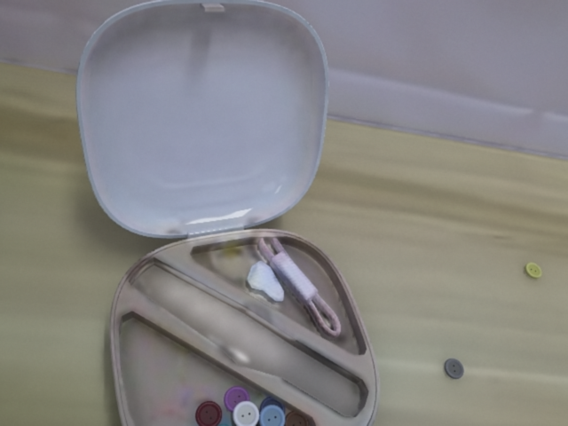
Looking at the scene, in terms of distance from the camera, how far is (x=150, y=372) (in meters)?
0.218

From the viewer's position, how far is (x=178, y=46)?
219mm

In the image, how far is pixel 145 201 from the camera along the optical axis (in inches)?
9.90

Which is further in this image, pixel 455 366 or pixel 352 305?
pixel 455 366

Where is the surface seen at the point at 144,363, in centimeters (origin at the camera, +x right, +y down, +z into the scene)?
(-6.2, 6.7, 22.0)

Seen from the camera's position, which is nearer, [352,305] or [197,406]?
[197,406]

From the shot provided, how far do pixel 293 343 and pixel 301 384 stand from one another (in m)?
0.019

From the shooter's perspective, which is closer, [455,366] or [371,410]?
[371,410]

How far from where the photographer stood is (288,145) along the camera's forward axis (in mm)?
264

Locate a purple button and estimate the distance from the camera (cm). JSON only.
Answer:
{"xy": [245, 396], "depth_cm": 21.9}

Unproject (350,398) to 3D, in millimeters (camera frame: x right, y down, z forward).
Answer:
(31, 86, 230)

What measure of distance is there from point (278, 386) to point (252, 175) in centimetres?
10.9

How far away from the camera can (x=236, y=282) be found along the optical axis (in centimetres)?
25.0

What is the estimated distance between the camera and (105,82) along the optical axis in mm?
215

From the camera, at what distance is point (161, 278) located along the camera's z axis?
24.3 centimetres

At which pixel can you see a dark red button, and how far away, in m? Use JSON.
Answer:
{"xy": [200, 417], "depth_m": 0.210}

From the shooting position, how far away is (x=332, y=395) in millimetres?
229

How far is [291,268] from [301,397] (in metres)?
0.063

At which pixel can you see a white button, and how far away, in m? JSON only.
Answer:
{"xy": [241, 421], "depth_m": 0.211}

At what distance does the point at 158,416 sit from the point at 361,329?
10.0 cm

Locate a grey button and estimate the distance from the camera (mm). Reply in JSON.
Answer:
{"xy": [451, 365], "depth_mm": 280}
